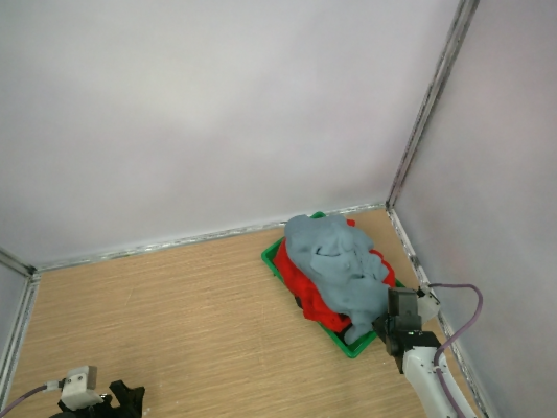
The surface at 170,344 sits 85 cm from the camera.
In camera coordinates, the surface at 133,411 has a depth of 64 cm.
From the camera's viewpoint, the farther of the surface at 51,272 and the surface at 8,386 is the surface at 51,272.
